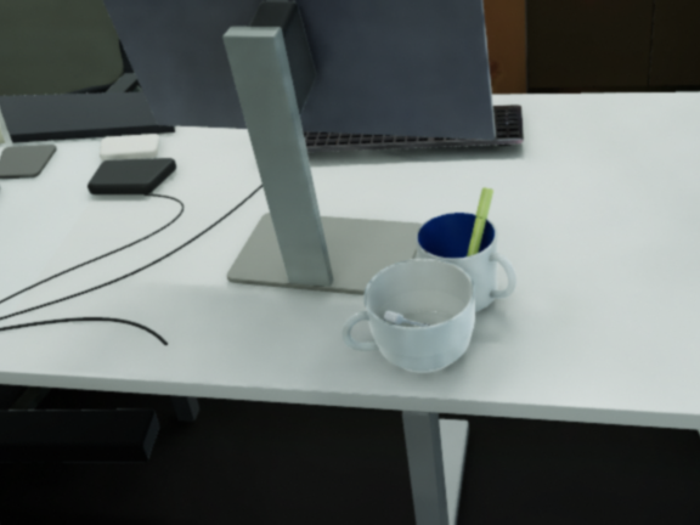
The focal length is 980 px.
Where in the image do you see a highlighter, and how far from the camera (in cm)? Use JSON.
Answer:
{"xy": [474, 243], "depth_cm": 128.0}

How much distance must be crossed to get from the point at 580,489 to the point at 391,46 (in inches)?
48.58

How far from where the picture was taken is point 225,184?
5.316ft

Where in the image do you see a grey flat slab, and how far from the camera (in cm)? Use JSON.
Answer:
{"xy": [7, 165], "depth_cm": 174.4}

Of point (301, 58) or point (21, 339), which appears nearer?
point (301, 58)

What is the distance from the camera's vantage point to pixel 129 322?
4.442 feet

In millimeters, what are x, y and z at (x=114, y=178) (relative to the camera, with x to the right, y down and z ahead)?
(-393, -141, 1637)

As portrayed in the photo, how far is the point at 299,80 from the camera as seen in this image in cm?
119.6

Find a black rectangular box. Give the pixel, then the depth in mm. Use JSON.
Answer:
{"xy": [130, 176], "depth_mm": 1633}

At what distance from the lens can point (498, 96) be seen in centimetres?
174.2

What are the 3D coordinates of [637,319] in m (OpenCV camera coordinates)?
(0.364, 0.072, 1.241)

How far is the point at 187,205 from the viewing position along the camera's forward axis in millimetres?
1581

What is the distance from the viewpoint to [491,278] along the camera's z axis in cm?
127.4

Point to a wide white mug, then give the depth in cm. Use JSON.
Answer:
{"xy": [389, 289], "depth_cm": 124.6}

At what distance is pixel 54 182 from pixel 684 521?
1.390 m

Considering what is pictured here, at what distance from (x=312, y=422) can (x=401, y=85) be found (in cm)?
125.3

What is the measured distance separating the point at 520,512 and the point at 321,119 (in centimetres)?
109.3

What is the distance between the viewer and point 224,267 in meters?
1.436

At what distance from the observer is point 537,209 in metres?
1.455

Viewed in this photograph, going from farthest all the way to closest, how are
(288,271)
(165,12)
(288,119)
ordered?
(288,271) → (165,12) → (288,119)

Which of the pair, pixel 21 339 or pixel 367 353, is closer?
pixel 367 353
